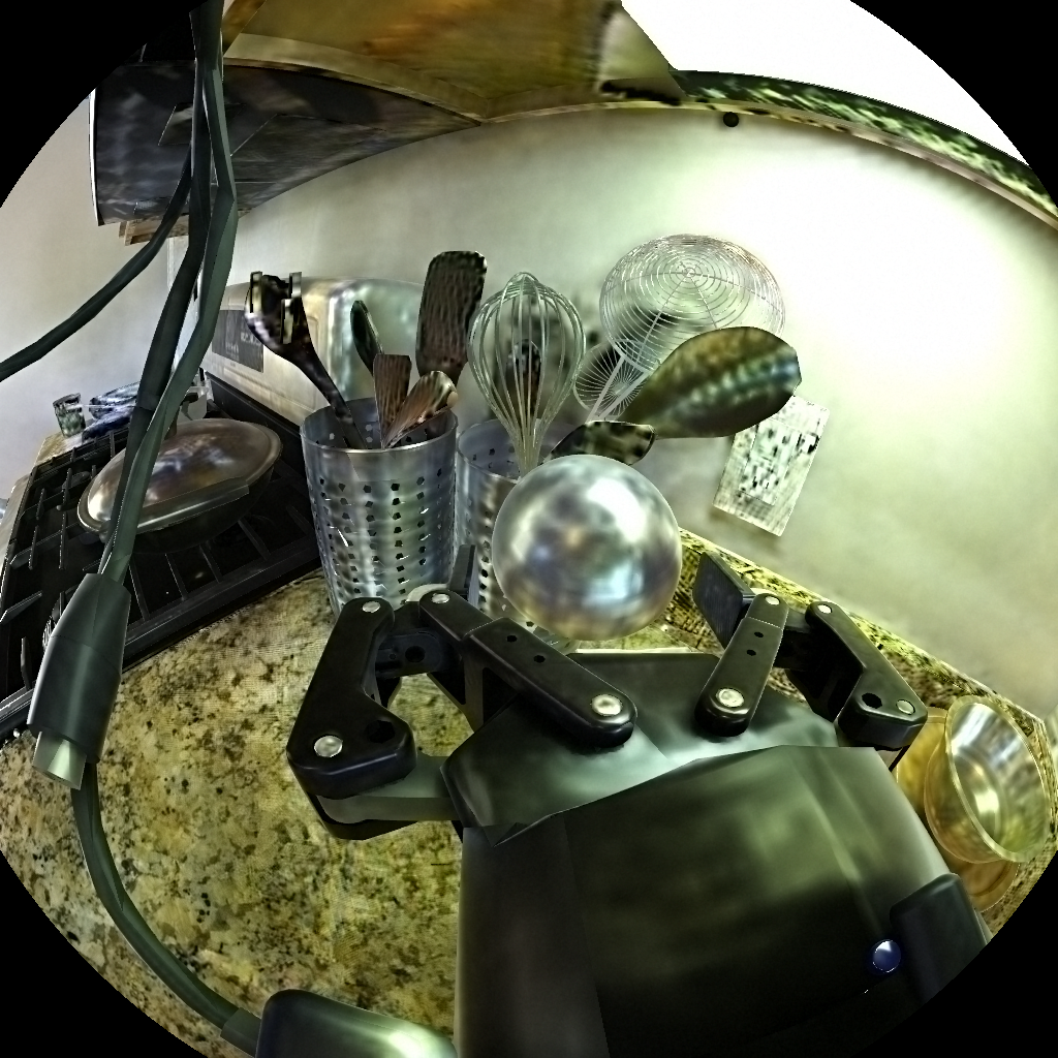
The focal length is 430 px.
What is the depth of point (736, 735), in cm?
6.9
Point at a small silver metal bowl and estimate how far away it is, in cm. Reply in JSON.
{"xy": [971, 714], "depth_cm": 16.9}
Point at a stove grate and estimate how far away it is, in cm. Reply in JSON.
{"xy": [271, 563], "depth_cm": 37.9}
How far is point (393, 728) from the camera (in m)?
0.070
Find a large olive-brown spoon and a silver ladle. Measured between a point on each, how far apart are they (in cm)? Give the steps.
Large olive-brown spoon: pixel (732, 370), depth ~ 19.0 cm
Silver ladle: pixel (600, 535), depth ~ 15.0 cm
Offset in the image plane ~ 11.4 cm
Depth offset = 19.0 - 15.0 = 4.0 cm
Distance = sqrt(offset in the image plane**2 + depth offset**2) = sqrt(11.4**2 + 4.0**2) = 12.1 cm
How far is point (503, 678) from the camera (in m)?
0.085
